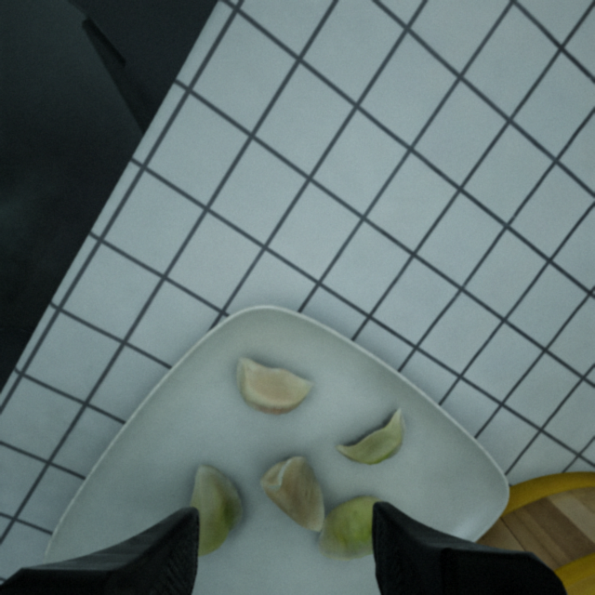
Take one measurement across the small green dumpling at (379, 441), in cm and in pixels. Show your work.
Physical size ~ 4.3 cm
Opposite edges: (349, 460), (405, 426)
Apparent size = sqrt((405 - 349)**2 + (460 - 426)**2) = 66 px
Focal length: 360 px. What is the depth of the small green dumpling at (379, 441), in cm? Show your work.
Depth = focal length * physical size / apparent size = 360 * 4.3 / 66 = 23.5 cm
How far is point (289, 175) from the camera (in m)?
0.204
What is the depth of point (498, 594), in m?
0.072
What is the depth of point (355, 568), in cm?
26.0
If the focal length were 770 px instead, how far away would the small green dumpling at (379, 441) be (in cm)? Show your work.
Depth = focal length * physical size / apparent size = 770 * 4.3 / 66 = 50.2 cm
